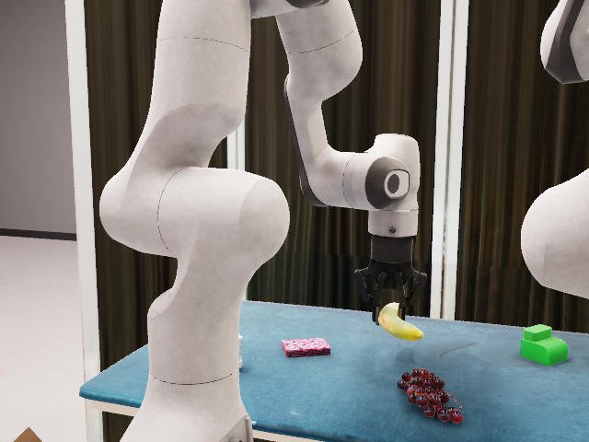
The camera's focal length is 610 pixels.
The green toy block at pixel (531, 348) sits forty-six inches from the camera.
The yellow banana at pixel (398, 331) appears at a camera distance of forty-two inches.
Measured point to point, the dark red grapes at pixel (421, 396) and the yellow banana at pixel (398, 331) are five inches apart.
From where the picture was taken, the point at (243, 354) is about forty-seven inches away.
In this image, the depth of the dark red grapes at pixel (421, 396) is roughly thirty-seven inches.
